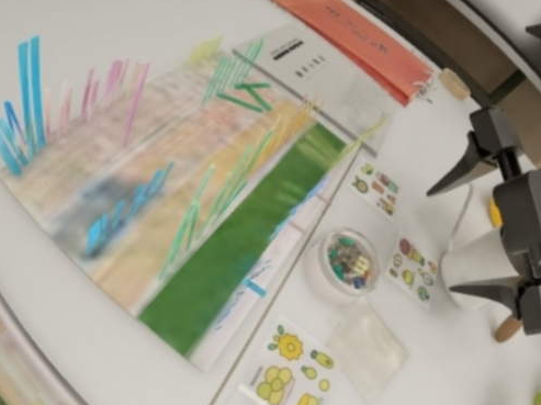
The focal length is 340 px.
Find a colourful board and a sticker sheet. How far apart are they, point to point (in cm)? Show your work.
Colourful board: pixel (227, 160), depth ~ 30.1 cm
Sticker sheet: pixel (370, 177), depth ~ 40.4 cm
Difference in the image plane ~ 15.2 cm
Depth difference = 40.4 - 30.1 = 10.3 cm
Straight-line distance = sqrt(difference in the image plane**2 + depth difference**2) = sqrt(15.2**2 + 10.3**2) = 18.4 cm
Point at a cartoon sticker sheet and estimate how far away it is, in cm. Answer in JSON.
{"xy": [413, 268], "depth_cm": 35.9}
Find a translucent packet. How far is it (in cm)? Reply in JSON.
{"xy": [367, 330], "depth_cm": 28.2}
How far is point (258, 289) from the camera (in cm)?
25.2
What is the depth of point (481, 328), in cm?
37.1
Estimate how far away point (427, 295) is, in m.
0.348
